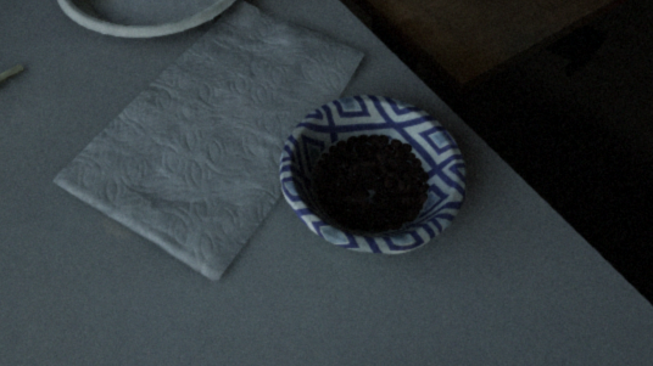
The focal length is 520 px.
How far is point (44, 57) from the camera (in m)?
0.544
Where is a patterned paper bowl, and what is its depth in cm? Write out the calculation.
Pixel: (295, 185)
Edges: (280, 163), (467, 184)
Apparent size = √((467 − 280)² + (184 − 163)²) = 188 px
True size ≈ 14.9 cm
Depth = focal length × true size / apparent size = 520 × 14.9 / 188 = 41.2 cm
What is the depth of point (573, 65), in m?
1.559
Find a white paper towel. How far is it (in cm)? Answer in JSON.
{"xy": [190, 165], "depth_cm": 46.2}
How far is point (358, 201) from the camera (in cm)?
43.3
